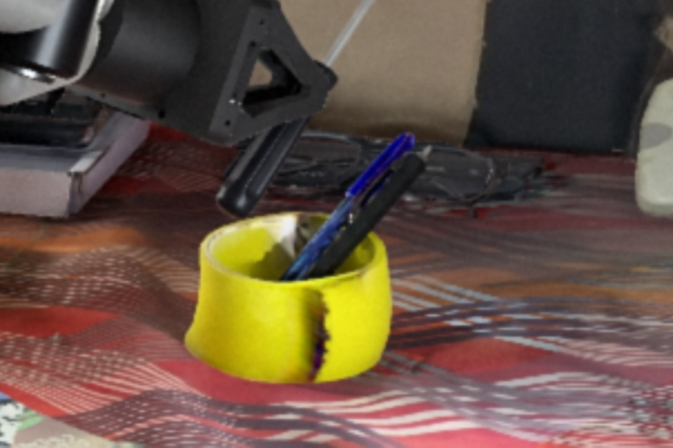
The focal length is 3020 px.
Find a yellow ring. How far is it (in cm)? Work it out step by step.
Pixel: (230, 310)
Opposite edges: (198, 297), (392, 297)
Span in the image = 392 - 198 = 194 px
True span ≈ 8.7 cm
Depth = focal length × true span / span in the image = 3020 × 8.7 / 194 = 135.4 cm
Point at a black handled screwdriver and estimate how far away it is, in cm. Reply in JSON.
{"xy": [268, 159], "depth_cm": 135.8}
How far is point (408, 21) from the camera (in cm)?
171.6
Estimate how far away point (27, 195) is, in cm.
155.3
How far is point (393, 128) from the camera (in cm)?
171.6
